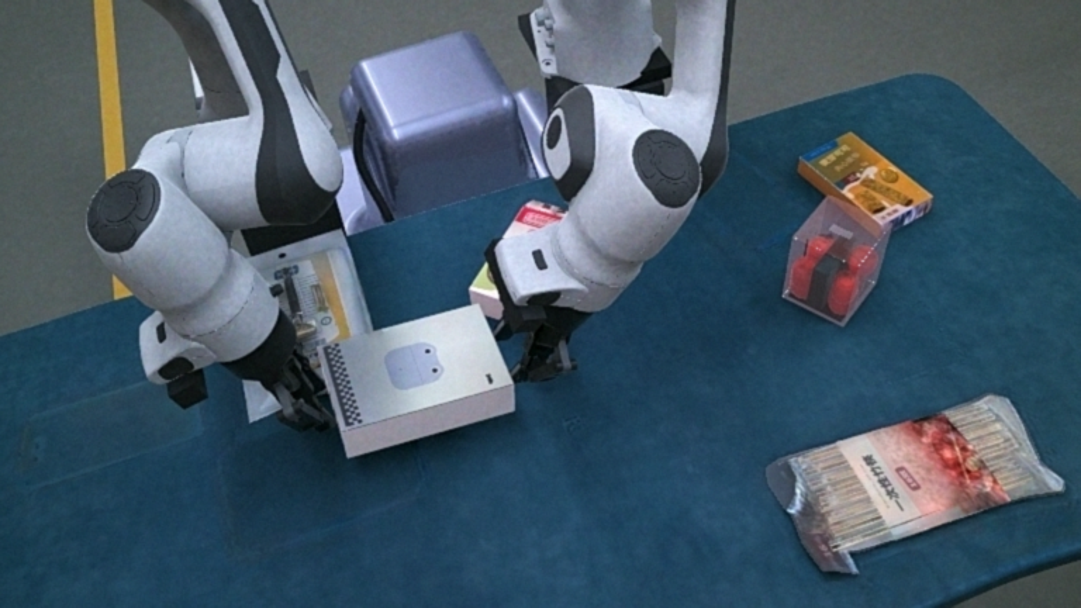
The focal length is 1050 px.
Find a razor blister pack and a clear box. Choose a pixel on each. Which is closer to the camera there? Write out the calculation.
Razor blister pack: pixel (283, 270), depth ~ 131.3 cm
Clear box: pixel (835, 286), depth ~ 119.1 cm
Comparison: 119.1 < 131.3
Answer: clear box
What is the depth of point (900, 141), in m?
1.42
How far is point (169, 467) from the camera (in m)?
1.17
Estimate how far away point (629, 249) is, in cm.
92.0
